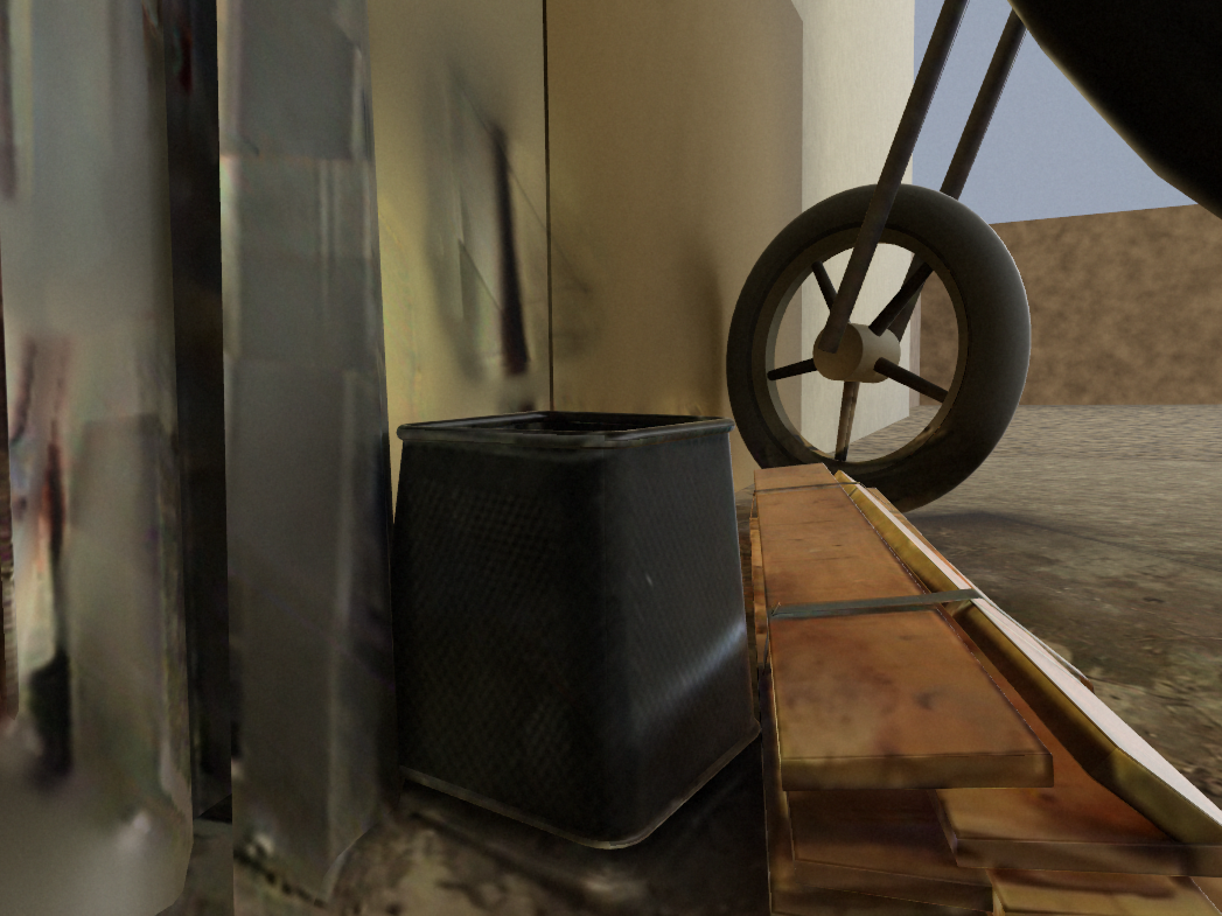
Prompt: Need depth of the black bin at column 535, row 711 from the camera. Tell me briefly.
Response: Depth: 412 millimetres.

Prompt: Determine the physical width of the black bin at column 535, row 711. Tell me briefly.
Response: Maybe 200 millimetres.

